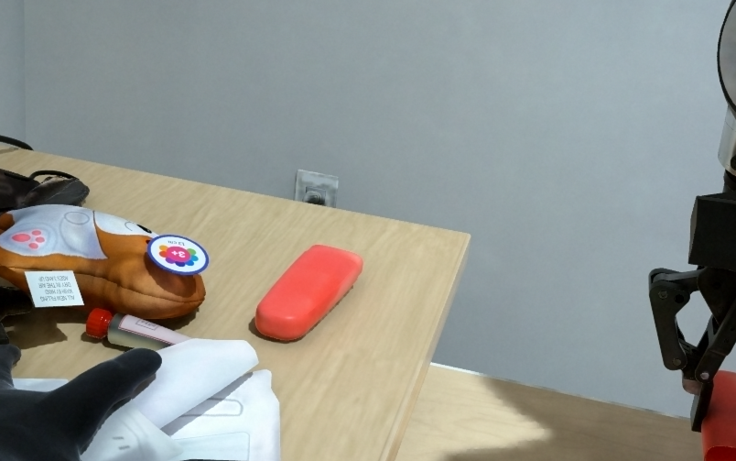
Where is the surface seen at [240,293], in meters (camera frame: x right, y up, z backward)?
(-0.085, -0.042, -0.708)

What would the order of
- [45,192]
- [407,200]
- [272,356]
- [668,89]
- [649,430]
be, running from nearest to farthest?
[272,356] < [649,430] < [45,192] < [668,89] < [407,200]

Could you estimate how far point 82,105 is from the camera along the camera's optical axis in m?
1.730

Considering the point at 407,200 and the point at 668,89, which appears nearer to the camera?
the point at 668,89

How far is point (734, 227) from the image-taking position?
518 mm

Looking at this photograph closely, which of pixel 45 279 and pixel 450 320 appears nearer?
pixel 45 279

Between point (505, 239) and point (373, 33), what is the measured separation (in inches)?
14.93

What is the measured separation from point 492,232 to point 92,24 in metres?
0.706

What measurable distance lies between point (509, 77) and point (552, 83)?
0.211 feet

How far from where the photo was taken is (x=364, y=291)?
731 millimetres

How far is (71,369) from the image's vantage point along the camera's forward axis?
0.598 metres

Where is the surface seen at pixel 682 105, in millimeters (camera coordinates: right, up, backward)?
(458, 181, -1513)

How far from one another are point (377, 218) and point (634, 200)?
0.822 meters

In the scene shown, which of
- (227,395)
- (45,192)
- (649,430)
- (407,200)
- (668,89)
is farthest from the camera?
(407,200)

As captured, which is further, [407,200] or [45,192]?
[407,200]

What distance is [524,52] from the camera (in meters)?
1.538

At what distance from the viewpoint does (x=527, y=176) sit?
5.260 ft

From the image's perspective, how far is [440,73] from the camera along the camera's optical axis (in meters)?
1.578

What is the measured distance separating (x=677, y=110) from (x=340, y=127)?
51.0 cm

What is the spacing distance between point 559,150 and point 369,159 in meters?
0.296

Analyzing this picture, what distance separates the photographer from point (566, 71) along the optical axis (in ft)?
5.033

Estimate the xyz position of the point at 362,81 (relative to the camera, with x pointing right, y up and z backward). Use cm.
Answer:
(-0.7, 22.7, -160.9)

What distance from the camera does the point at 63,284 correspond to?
0.610 meters
